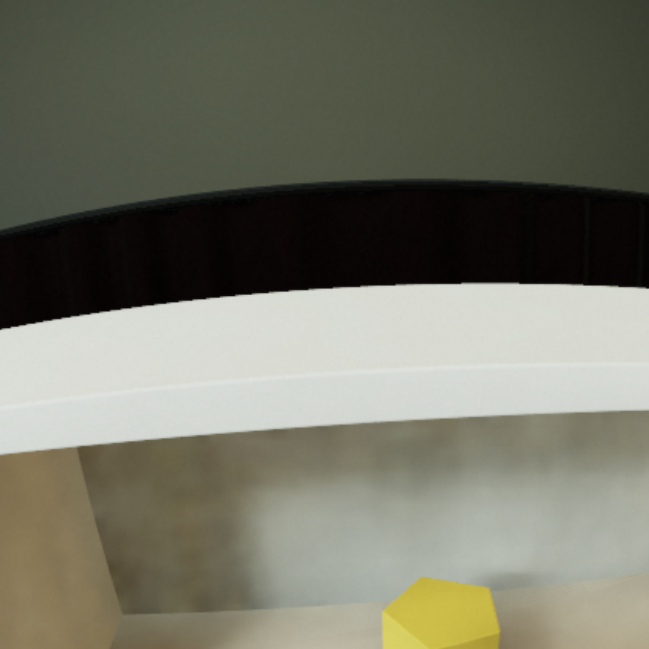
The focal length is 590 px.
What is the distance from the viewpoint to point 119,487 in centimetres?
22.7

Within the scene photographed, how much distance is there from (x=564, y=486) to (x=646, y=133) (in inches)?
59.83

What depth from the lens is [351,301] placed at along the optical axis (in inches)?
7.64

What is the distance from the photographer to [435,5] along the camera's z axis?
1.34 metres

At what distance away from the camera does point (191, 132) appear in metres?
1.39

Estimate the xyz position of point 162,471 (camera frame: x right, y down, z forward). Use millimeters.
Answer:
(-65, 57, 226)

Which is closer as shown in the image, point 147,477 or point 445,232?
point 147,477

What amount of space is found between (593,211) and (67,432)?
102.0 cm

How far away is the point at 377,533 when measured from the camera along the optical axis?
0.23 m

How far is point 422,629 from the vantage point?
0.16 m

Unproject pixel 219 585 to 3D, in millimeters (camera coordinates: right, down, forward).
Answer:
(-47, 112, 236)

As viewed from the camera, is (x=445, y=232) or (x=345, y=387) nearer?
(x=345, y=387)

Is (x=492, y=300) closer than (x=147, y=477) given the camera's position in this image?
Yes

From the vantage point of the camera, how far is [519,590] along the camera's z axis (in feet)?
0.79

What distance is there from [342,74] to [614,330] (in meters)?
1.38

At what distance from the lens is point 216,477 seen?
22.7 centimetres

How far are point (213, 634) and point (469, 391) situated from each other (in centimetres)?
18.1
